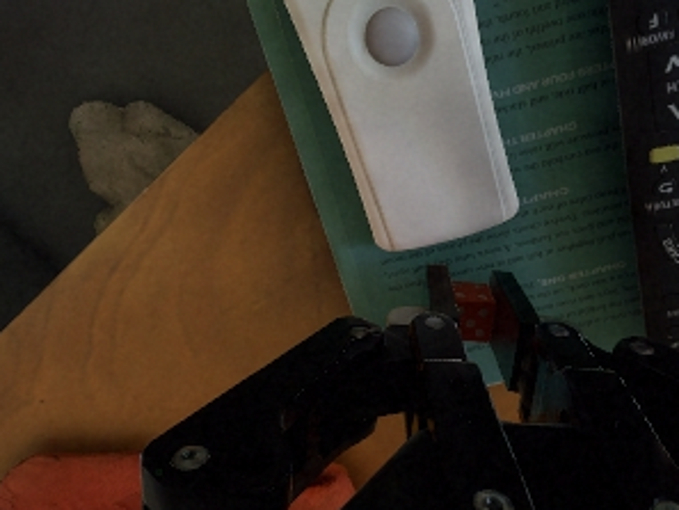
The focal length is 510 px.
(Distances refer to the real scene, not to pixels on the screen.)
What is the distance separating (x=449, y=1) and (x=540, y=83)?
0.175 feet

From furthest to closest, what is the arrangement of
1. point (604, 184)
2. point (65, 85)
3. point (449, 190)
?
point (65, 85) → point (604, 184) → point (449, 190)

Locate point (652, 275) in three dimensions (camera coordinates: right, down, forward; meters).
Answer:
(0.101, 0.006, 0.154)

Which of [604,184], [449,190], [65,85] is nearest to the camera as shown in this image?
[449,190]

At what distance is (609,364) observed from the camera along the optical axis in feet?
0.391

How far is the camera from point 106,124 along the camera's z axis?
392 millimetres

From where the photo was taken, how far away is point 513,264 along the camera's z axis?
18.1 cm

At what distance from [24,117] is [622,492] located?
50.4cm

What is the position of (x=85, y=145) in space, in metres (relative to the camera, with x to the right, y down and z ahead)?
(-0.183, -0.082, 0.394)

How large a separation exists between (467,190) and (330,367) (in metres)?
0.068

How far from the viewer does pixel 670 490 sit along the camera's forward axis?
7.2cm

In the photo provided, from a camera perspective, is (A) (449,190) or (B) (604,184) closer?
(A) (449,190)

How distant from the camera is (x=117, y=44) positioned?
1.367 ft

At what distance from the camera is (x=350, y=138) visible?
14.1cm

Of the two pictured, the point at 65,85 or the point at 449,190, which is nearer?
the point at 449,190

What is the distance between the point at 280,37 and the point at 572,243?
123 mm

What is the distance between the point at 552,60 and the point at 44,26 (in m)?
0.415

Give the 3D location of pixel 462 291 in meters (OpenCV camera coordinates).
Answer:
(0.041, 0.011, 0.162)

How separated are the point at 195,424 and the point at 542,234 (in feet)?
0.439

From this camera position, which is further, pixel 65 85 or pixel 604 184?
pixel 65 85

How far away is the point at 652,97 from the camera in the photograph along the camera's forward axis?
0.133 metres

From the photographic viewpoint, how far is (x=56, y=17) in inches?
16.33

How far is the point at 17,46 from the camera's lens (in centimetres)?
42.7
